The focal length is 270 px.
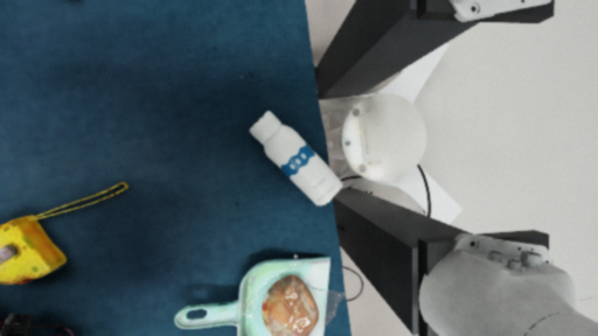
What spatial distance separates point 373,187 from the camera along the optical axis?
116.5 centimetres

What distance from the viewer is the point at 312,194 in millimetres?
359

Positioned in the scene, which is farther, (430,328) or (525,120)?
(525,120)

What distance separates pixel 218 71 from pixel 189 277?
288 millimetres

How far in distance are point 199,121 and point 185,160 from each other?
0.06 m

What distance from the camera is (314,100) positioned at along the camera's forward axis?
39.2cm

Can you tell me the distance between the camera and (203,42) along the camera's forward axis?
370 mm

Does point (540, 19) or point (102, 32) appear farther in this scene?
point (540, 19)

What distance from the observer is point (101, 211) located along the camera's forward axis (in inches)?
14.37

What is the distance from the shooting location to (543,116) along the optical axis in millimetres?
1247

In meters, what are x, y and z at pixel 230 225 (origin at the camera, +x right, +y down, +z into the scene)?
(-0.096, 0.082, 0.387)

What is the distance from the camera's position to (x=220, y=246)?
38.7 centimetres

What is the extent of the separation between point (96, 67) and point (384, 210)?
635 millimetres

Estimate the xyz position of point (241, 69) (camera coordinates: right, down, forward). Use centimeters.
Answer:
(-8.0, -13.6, 37.7)

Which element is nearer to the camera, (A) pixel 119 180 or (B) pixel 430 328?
(A) pixel 119 180

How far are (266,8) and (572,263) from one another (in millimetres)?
1774

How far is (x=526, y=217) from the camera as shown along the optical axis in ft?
4.15
